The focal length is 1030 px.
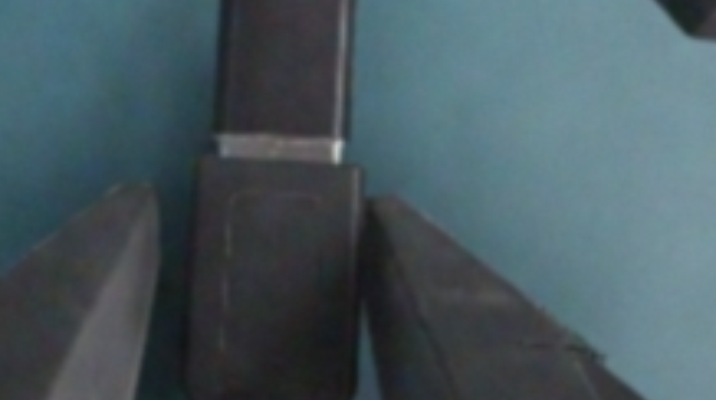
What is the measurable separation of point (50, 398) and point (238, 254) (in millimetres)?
31

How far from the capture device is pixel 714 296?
5.04 inches

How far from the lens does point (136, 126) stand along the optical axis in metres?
0.12

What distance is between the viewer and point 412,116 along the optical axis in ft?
0.41

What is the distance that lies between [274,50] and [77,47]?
0.106 feet

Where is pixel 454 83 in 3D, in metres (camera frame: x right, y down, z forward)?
(0.012, -0.014, 0.126)

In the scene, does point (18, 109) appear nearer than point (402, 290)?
No

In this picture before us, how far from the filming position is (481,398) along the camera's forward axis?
72 millimetres

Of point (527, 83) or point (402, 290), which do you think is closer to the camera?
point (402, 290)

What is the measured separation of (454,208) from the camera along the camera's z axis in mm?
125

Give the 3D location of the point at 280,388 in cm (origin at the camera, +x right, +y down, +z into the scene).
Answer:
(-0.7, 1.7, 9.7)

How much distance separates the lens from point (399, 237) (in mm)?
95

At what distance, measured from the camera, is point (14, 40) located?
119 mm

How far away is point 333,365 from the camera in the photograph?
0.10 metres

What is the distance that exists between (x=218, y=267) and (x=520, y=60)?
5.0cm
